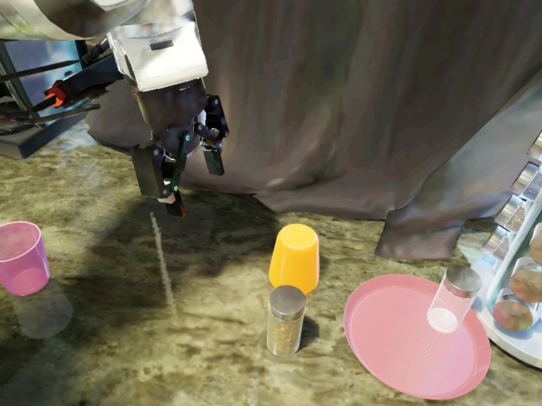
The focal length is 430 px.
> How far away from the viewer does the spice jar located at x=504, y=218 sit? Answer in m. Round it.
0.58
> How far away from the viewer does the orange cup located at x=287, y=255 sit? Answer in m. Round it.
0.59
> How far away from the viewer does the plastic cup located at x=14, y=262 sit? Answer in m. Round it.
0.55
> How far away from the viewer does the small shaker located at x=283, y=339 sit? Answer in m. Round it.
0.52
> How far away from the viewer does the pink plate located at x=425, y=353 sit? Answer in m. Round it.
0.56
